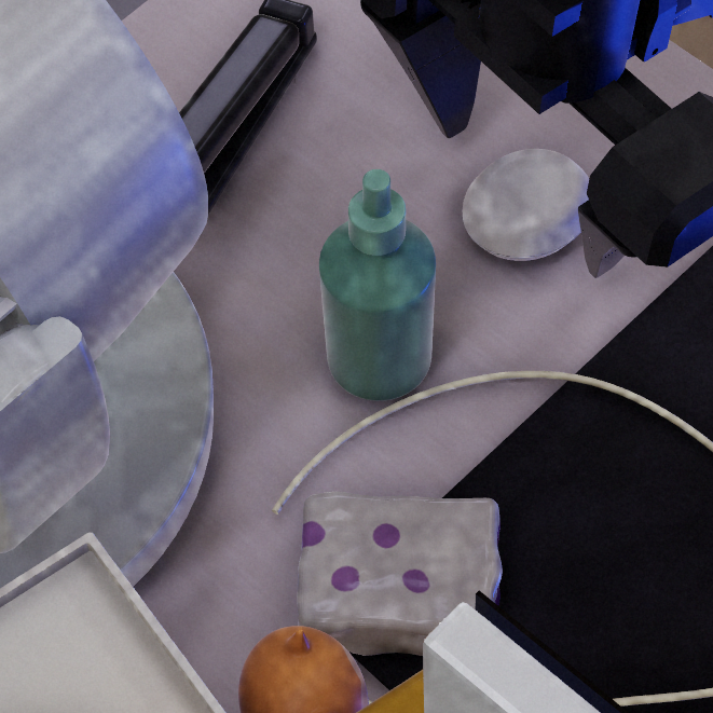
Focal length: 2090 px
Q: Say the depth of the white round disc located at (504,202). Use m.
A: 0.850
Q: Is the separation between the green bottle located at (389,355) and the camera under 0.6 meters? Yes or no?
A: no
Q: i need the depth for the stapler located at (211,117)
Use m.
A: 0.863
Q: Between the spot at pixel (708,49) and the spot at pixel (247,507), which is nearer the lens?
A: spot at pixel (247,507)
